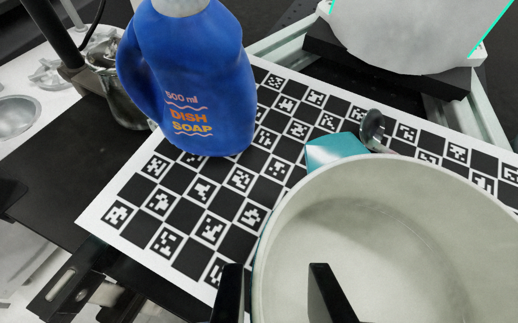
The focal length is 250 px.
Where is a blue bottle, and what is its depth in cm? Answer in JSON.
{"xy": [169, 57], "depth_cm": 10.8}
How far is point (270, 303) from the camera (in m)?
0.14
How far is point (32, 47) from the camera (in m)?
0.81
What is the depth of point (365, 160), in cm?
12.2
